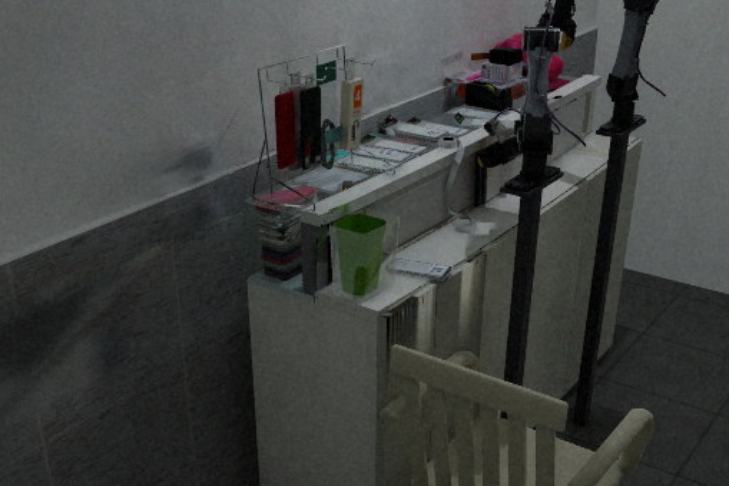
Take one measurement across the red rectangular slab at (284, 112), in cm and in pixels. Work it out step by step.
Physical size ~ 20.9 cm
Edge pixels: (283, 78), (286, 167)
Size in pixels = sqrt((286 - 283)**2 + (167 - 78)**2) = 89 px
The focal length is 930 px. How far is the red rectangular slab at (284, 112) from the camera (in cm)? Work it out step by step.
Distance from the camera = focal length * physical size / size in pixels = 930 * 20.9 / 89 = 218.4 cm
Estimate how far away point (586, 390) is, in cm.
329.7
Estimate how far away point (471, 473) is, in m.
2.196
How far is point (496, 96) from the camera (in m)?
3.037
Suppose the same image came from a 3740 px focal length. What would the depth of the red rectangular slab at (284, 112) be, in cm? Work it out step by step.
Distance from the camera = focal length * physical size / size in pixels = 3740 * 20.9 / 89 = 878.3 cm
